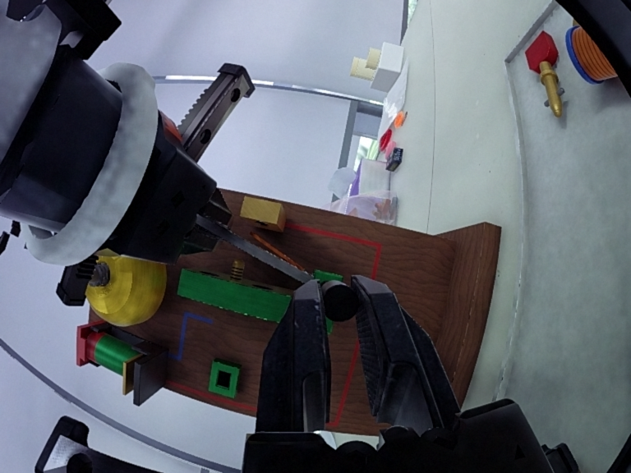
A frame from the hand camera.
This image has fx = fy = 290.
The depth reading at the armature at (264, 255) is 16.0 cm.
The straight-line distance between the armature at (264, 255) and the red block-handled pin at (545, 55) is 20.8 cm.
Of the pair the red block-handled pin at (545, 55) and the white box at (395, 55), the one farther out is the white box.
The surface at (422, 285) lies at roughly 19.4 cm from the camera.
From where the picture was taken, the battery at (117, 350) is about 15.8 cm away.
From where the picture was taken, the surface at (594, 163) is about 8.3 cm away.
